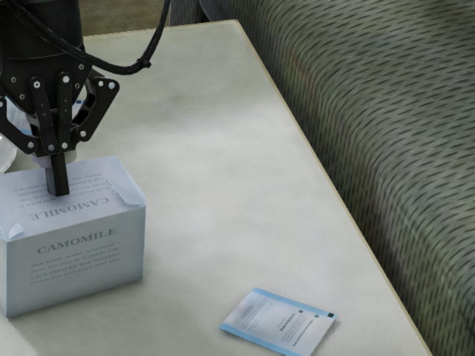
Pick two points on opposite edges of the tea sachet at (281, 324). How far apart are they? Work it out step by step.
Physical span ≈ 8.2 cm
Opposite edges: (233, 309), (322, 338)
Span in pixels = √((322 − 233)² + (338 − 309)²) = 94 px
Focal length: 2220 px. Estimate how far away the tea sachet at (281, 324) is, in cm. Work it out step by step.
Distance from the camera = focal length × physical span ÷ span in pixels = 2220 × 8.2 ÷ 94 = 193.7 cm
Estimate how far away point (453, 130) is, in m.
2.195
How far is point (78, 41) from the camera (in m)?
1.855
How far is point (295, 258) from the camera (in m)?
2.008
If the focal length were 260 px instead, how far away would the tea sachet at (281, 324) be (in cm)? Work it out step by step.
Distance from the camera = focal length × physical span ÷ span in pixels = 260 × 8.2 ÷ 94 = 22.7 cm
